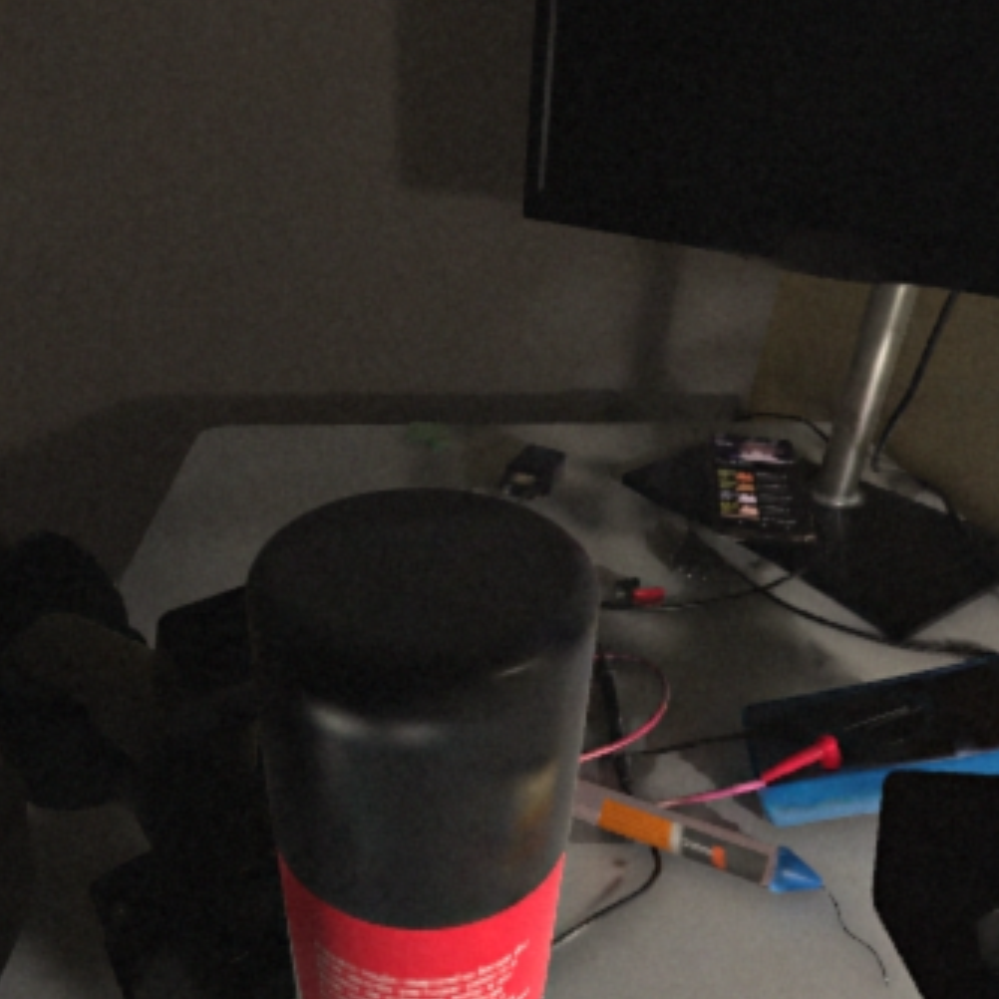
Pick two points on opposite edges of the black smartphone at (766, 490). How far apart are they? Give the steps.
Real size ≈ 7.5 cm
Endpoints: (709, 490), (804, 490)
Size in the image = 804 − 709 = 95 px
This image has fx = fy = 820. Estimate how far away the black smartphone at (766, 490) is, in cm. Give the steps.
Distance = focal length × real size / size in the image = 820 × 7.5 / 95 = 64.7 cm
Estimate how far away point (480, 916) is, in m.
0.126
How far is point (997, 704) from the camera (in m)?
0.366
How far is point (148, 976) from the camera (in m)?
0.195
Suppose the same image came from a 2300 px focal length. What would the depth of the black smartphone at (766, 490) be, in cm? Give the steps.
Distance = focal length × real size / size in the image = 2300 × 7.5 / 95 = 181.6 cm
